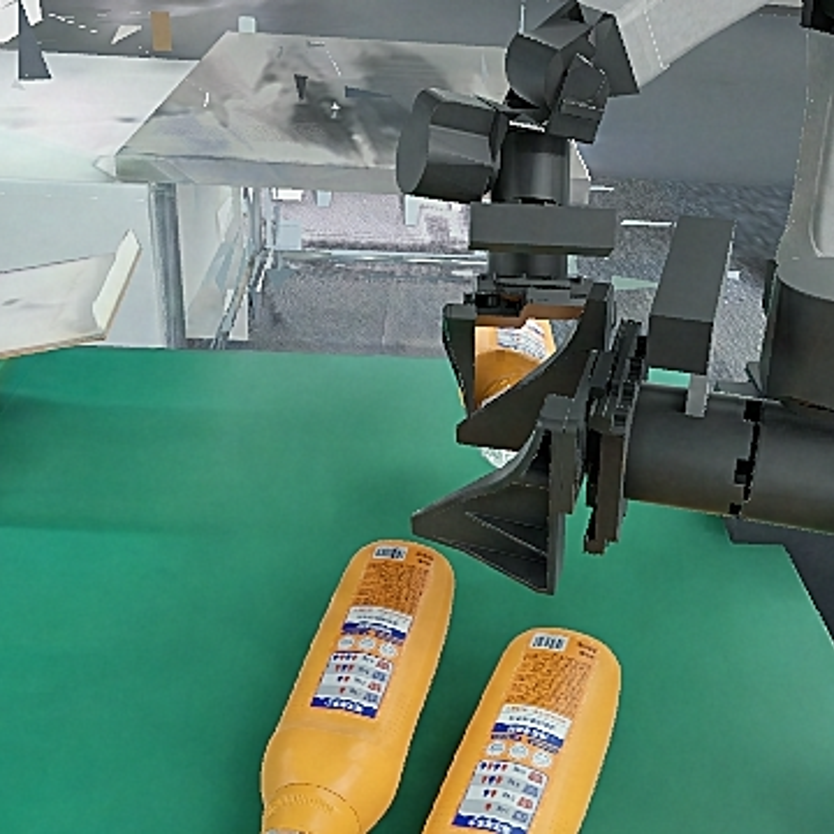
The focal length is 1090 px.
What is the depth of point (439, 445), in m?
1.097
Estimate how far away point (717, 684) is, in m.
0.816
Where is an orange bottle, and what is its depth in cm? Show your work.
Position in the image: (529, 717)
Opposite edges: (473, 720), (597, 774)
Size in the image = sqrt((597 - 473)^2 + (774 - 720)^2) = 135 px
Real size: about 8.3 cm
Depth = focal length * real size / size in the image = 1090 * 8.3 / 135 = 67.0 cm
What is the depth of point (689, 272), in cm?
45.4
